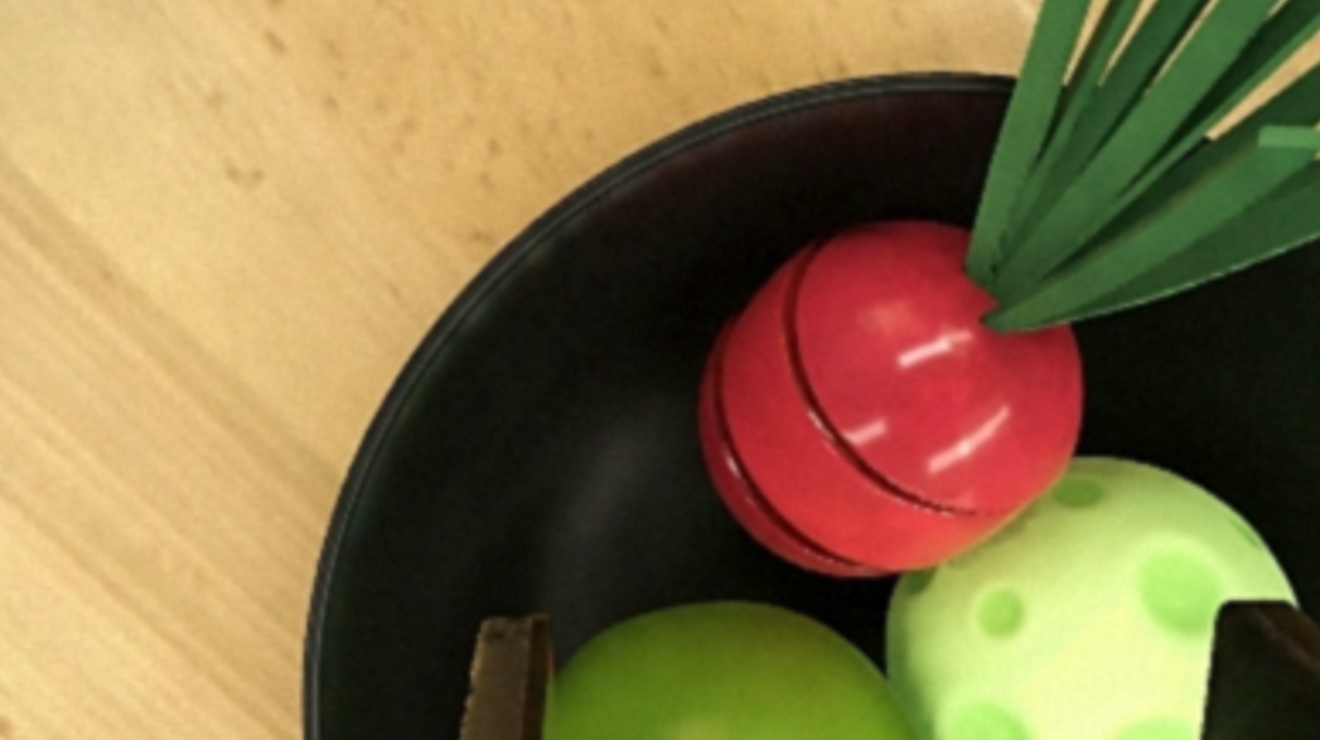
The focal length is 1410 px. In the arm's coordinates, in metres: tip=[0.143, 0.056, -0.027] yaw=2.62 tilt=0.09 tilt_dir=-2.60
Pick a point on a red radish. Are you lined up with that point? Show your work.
Red radish: at (1072, 237)
Going straight down, the gripper lands at: (772, 539)
Error right in the picture ≈ 0.032 m
Error up in the picture ≈ 0.047 m
Picture right, in the arm's axes = (cos(yaw), sin(yaw)) = (cos(2.62), sin(2.62)) = (-0.867, 0.498)
Picture up, in the arm's axes = (-sin(yaw), cos(yaw)) = (-0.498, -0.867)
Move = error right * picture right + error up * picture up = 0.032 * (-0.867, 0.498) + 0.047 * (-0.498, -0.867) = (-0.051, -0.025) m
Target = tip + move = (0.143, 0.056) + (-0.051, -0.025) = (0.092, 0.031) m
Distance to move = sqrt((-0.051)^2 + (-0.025)^2) = 0.057 m
Lined up (within 0.02 m)? 0.057 >= 0.02, so no
